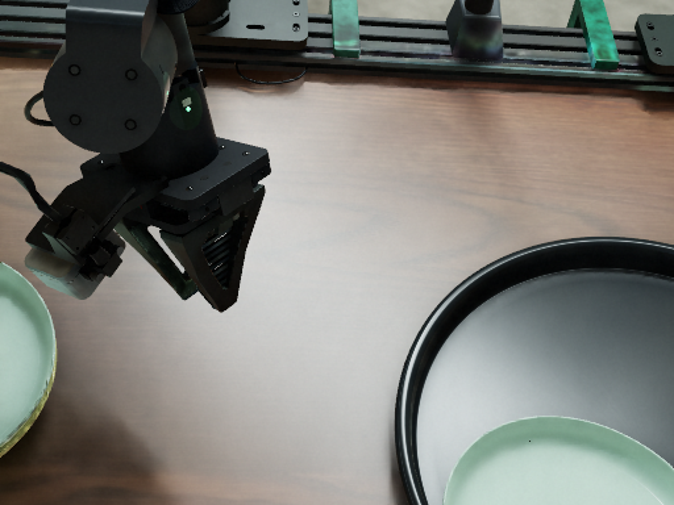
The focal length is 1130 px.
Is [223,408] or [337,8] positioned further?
[337,8]

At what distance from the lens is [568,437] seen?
78.2 cm

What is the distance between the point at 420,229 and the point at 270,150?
14.4 centimetres

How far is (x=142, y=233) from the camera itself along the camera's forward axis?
68.0cm

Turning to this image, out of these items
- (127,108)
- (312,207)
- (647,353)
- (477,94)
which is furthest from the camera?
(477,94)

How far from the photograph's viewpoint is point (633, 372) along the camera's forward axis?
0.83 meters

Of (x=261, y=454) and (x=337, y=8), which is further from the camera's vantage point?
(x=337, y=8)

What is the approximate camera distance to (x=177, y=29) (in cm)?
61.0

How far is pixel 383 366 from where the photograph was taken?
0.82m

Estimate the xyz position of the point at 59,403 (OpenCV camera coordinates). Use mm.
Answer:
(-190, 103, 779)

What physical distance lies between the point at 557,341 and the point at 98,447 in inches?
13.45

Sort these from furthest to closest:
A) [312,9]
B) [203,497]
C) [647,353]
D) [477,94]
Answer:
1. [312,9]
2. [477,94]
3. [647,353]
4. [203,497]

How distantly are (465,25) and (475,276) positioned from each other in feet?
0.86

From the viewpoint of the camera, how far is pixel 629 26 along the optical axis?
7.413 ft

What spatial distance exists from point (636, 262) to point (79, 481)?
455 mm

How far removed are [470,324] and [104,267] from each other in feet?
1.09

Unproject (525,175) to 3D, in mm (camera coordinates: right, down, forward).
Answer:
(159, -65, 953)

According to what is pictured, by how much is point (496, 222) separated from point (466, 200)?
0.03 metres

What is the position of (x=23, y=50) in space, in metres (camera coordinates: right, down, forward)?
(-0.271, -0.174, 0.978)

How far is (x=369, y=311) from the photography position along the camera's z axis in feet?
2.79

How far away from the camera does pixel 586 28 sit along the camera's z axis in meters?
1.04

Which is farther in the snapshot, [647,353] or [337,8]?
[337,8]

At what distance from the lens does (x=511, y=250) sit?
2.954 feet
